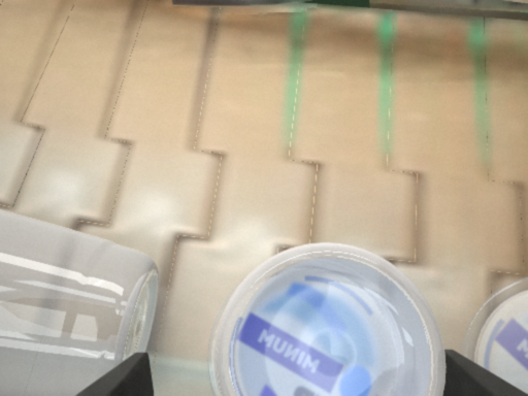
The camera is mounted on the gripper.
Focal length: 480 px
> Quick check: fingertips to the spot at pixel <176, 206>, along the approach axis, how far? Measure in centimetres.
About 7.7 cm.
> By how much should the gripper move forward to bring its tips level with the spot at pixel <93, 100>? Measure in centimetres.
About 10.7 cm.
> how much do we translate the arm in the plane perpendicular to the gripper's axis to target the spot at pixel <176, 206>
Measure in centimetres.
4.1 cm to the left, then 1.0 cm up.
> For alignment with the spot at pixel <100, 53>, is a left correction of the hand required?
Yes.
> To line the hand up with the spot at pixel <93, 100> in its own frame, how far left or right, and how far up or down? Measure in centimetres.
8.0 cm to the left, then 4.5 cm up.
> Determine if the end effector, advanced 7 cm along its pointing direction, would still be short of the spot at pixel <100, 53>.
Yes.
